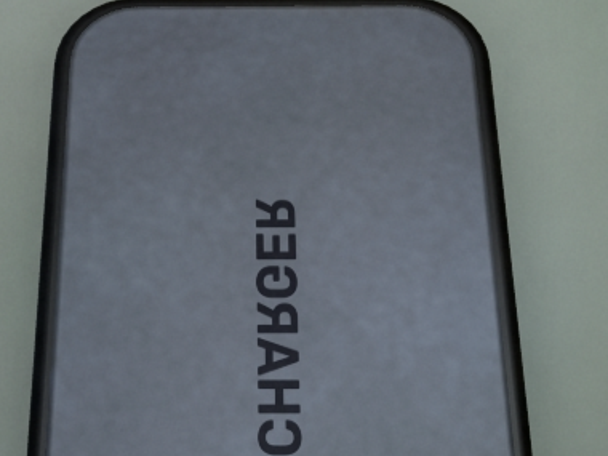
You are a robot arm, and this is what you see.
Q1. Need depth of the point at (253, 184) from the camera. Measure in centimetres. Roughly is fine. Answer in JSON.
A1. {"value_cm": 11}

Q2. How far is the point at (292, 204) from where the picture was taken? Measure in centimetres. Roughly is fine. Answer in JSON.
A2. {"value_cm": 11}

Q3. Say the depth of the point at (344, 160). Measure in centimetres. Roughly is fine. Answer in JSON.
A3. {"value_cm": 11}

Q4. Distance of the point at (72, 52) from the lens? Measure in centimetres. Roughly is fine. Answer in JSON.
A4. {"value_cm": 11}

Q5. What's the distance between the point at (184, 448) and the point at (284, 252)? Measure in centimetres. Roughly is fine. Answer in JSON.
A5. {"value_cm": 2}

